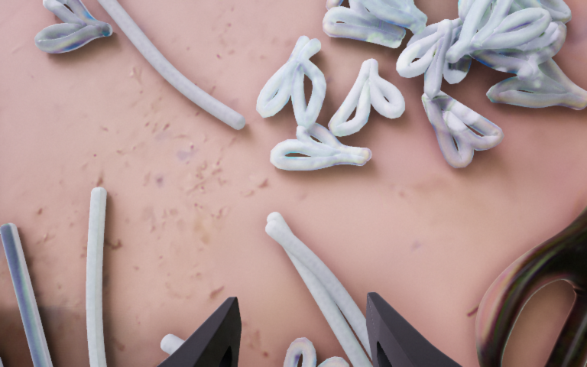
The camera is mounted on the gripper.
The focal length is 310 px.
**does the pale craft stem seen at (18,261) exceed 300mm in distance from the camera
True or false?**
false

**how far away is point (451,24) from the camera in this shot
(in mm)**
140mm

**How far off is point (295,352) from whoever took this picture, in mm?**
137mm

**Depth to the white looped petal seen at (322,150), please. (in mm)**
141mm

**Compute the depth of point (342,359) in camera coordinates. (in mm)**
139mm

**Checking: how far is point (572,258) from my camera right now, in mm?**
130mm

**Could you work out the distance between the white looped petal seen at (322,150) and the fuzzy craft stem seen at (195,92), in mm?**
66mm

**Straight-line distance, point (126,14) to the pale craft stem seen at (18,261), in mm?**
130mm

